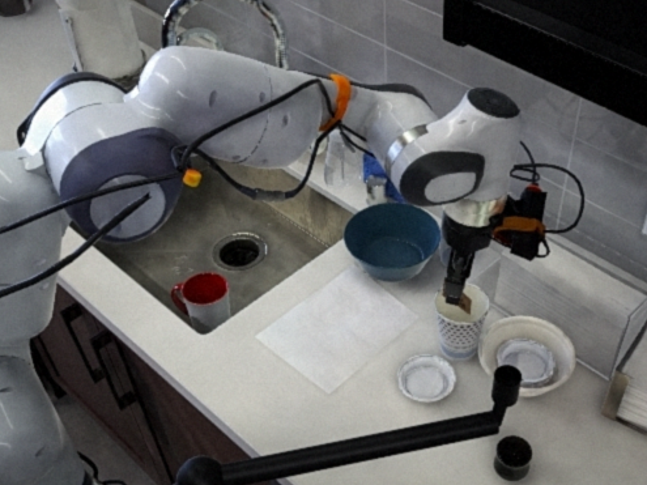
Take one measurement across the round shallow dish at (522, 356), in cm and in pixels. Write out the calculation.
Actual size ≈ 9.1 cm
Edge pixels: (505, 342), (547, 376)
Size in pixels = √((547 - 505)² + (376 - 342)²) = 54 px
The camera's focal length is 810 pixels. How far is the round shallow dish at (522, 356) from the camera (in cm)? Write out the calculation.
Distance from the camera = focal length · actual size / size in pixels = 810 · 9.1 / 54 = 136.5 cm
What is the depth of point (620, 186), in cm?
125.3
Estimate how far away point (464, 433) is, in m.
0.730
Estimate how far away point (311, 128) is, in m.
0.865
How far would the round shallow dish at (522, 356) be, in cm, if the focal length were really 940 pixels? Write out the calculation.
Distance from the camera = focal length · actual size / size in pixels = 940 · 9.1 / 54 = 158.4 cm
